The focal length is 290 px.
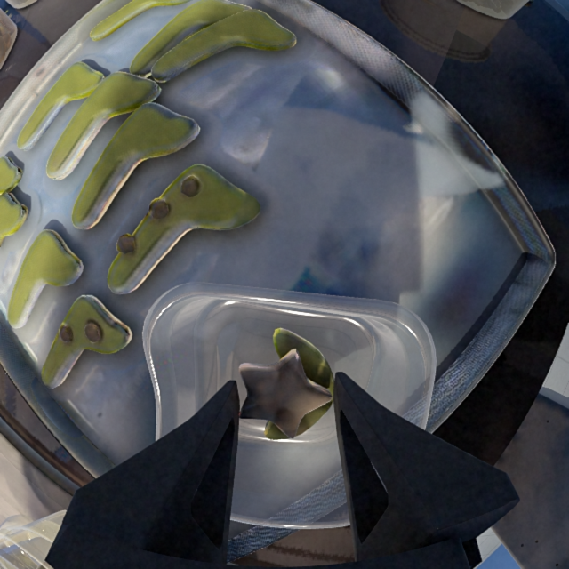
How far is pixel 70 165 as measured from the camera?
0.11 meters

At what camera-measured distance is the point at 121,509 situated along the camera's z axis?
1.34 inches

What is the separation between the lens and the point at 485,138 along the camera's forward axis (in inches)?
4.60

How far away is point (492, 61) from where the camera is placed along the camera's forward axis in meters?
0.11

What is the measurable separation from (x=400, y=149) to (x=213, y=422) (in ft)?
0.43

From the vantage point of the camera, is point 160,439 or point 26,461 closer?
point 160,439

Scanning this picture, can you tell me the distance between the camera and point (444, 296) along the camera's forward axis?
4.71 inches

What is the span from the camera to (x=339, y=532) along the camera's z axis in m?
0.13

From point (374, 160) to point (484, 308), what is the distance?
0.09 meters

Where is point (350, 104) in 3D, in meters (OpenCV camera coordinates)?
(0.031, -0.083, 0.114)

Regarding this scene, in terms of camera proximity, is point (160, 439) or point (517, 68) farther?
point (517, 68)

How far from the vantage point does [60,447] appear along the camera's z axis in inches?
5.04

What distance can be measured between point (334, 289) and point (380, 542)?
0.09 metres

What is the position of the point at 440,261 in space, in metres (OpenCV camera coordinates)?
(0.071, -0.010, 0.119)

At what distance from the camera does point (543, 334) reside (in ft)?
0.41

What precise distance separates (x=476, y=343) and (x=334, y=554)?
6.40 inches
